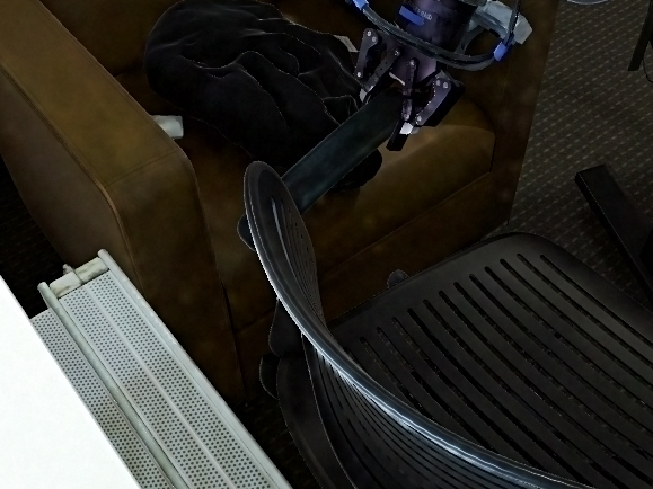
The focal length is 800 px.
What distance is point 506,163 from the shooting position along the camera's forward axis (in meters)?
1.49

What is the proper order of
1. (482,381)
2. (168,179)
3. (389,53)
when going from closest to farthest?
(389,53) < (168,179) < (482,381)

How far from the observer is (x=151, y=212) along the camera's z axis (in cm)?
97.4

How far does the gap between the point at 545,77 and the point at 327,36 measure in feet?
3.12

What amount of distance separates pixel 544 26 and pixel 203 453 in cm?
86.5

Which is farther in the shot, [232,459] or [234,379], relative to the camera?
[234,379]

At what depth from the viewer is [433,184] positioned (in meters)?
1.36

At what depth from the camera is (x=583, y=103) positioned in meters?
2.03

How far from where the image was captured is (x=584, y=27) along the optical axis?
87.97 inches

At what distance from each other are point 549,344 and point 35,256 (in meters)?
1.17

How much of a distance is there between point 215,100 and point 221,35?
173mm

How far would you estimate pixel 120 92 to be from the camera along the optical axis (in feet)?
3.44

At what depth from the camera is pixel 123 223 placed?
959mm

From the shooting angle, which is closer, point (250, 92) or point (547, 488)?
point (547, 488)

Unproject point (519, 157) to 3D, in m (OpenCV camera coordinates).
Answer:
(0.363, -0.165, 1.503)

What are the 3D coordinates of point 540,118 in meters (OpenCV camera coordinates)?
(0.537, -0.315, 1.997)

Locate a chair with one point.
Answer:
(346, 428)

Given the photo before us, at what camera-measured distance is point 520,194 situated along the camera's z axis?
1.83m
